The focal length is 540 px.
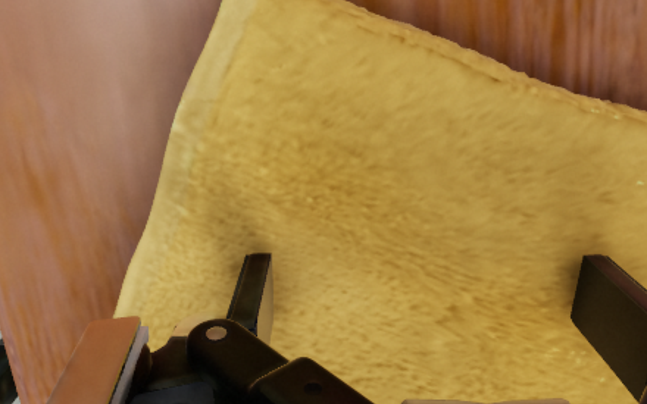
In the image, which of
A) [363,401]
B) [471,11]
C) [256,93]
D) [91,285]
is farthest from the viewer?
[91,285]

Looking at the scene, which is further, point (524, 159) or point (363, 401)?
point (524, 159)

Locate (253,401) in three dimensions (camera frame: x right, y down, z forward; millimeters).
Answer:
(-12, 33, 92)

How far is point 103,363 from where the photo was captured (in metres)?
0.094

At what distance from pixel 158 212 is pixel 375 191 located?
5.9cm

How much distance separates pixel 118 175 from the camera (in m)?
0.164

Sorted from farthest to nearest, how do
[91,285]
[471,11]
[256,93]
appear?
[91,285] > [471,11] > [256,93]

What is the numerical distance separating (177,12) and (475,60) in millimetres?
83

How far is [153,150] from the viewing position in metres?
0.162

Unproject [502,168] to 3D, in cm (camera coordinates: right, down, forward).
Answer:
(4.6, -0.9, 13.7)

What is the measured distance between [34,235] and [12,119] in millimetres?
37

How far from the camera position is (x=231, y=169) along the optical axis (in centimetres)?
13.1

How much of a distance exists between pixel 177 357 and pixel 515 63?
120mm

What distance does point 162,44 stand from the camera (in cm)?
15.1

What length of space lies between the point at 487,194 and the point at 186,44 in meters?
0.093

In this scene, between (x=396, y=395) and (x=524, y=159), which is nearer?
(x=524, y=159)

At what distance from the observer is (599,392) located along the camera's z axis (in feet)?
0.554

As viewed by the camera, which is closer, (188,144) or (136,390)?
(136,390)

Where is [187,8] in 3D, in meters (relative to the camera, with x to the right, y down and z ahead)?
(-0.038, -0.055, 0.148)

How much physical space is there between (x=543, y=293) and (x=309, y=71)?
0.300 feet

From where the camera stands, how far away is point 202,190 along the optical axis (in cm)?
13.7

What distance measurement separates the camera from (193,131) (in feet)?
0.422

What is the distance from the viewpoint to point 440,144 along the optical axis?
0.437 feet
